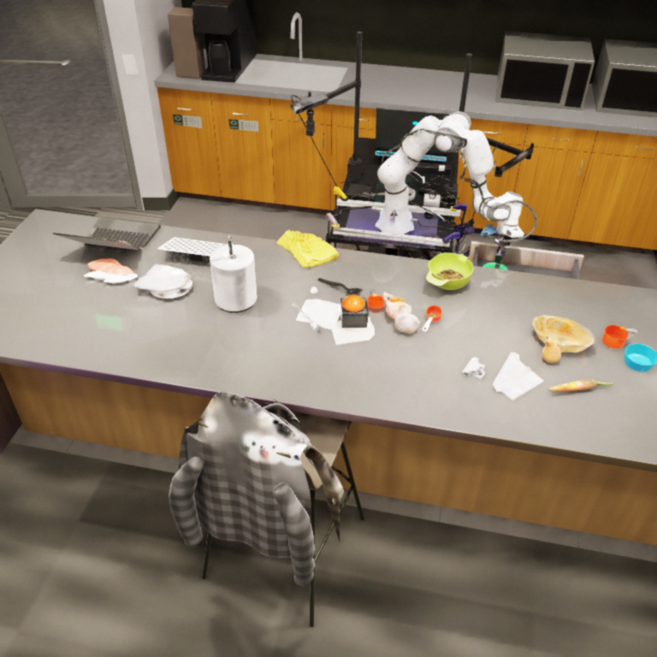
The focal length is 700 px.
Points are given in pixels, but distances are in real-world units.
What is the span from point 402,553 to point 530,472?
2.143 ft

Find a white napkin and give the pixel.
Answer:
(330, 316)

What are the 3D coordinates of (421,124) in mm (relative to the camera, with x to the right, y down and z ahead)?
(390, -857, 2958)

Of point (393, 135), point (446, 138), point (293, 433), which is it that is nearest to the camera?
point (293, 433)

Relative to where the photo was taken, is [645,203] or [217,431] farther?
[645,203]

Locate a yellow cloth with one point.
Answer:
(306, 254)

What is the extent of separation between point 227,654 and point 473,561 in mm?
1087

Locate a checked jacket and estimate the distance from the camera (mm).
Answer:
(225, 473), 2360 mm

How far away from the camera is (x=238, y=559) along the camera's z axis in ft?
9.927

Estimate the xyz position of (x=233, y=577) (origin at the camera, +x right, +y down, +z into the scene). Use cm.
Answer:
(-39.8, 104.6, 296.4)

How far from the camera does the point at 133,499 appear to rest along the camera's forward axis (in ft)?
10.654

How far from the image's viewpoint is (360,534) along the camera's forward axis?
3121mm

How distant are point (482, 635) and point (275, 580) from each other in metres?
0.859

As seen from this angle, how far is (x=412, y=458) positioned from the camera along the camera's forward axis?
120.07 inches

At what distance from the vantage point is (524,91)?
167.69 inches

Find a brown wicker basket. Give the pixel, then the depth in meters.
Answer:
(571,335), 2.744 meters

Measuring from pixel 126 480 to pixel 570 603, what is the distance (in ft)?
6.682

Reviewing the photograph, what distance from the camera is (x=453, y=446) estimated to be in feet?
9.667

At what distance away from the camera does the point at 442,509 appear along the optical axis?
126.80 inches

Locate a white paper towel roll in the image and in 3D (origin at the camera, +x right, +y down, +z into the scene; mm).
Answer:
[227,283], at (-389, -174, 2725)

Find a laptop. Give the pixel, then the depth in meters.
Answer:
(128, 233), 3.218 meters

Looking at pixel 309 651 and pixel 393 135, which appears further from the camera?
pixel 393 135

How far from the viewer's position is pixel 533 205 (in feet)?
15.068
